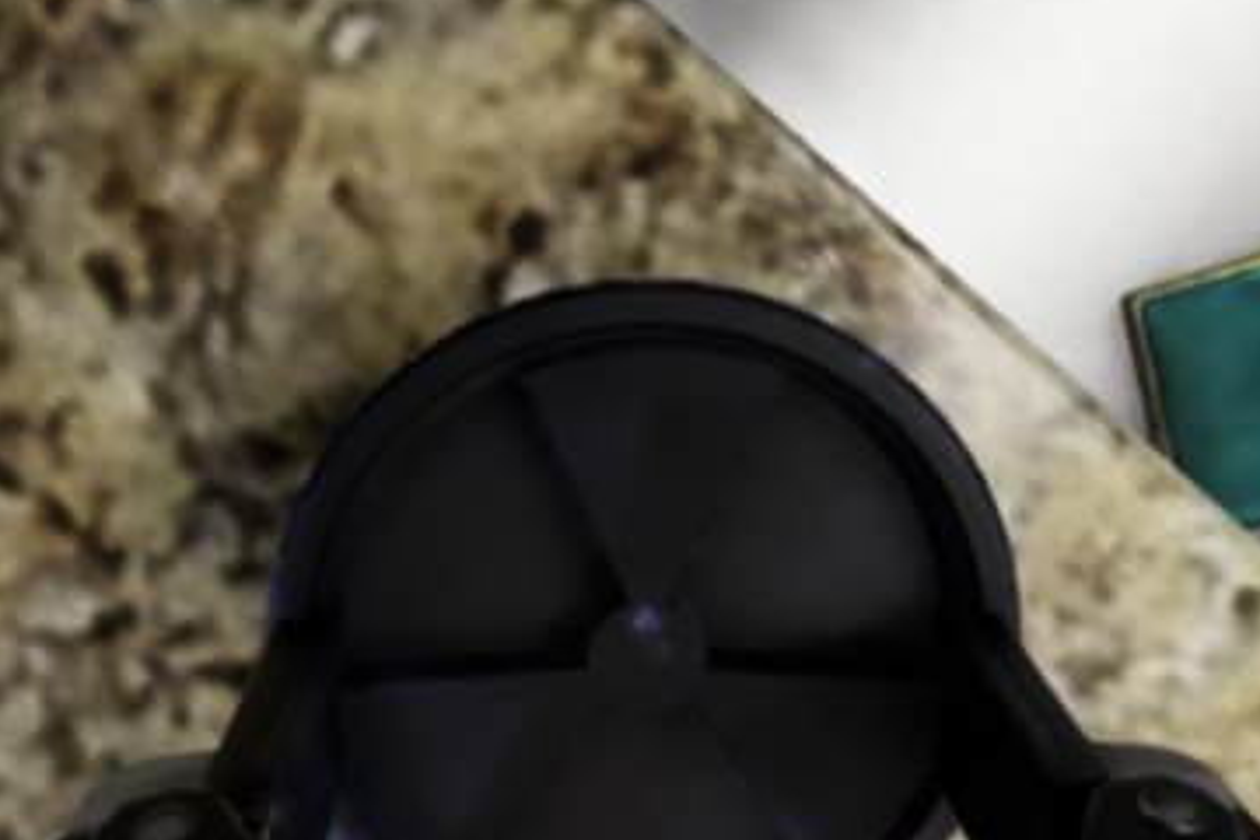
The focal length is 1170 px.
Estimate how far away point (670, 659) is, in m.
0.14
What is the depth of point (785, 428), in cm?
14.1
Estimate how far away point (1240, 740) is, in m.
0.19
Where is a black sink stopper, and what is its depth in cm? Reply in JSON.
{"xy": [638, 796], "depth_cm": 14.9}
